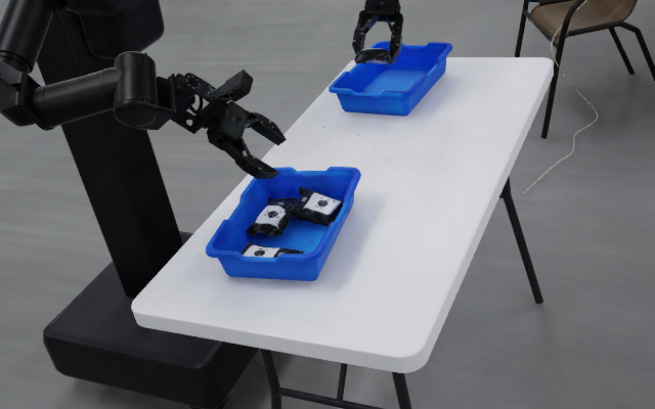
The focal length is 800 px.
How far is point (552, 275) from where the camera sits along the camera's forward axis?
257.4cm

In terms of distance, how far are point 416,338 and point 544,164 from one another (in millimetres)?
1987

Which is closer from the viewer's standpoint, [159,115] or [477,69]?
[159,115]

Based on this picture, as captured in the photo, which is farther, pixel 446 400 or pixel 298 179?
pixel 446 400

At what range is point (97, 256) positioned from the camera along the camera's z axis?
316.6 centimetres

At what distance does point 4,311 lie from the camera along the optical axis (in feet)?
9.705

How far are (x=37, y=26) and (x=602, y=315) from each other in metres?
1.741

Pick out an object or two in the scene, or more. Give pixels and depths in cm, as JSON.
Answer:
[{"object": "black packet", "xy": [275, 219], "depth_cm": 166.1}, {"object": "empty blue bin", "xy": [399, 98], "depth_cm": 199.2}]

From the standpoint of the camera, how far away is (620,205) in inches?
111.43

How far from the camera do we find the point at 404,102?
78.68 inches

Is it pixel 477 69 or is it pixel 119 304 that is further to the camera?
pixel 119 304

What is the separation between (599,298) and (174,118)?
4.972 ft

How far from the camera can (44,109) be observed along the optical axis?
145.0cm

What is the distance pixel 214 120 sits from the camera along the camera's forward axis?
5.003 ft

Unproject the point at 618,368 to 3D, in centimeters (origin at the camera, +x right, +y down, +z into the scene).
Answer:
(79.7, 45.0, 219.5)

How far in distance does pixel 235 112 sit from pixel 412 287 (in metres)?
0.478

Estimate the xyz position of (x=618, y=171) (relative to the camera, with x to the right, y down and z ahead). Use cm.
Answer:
(109.4, -12.5, 301.3)

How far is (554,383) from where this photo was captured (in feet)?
7.183
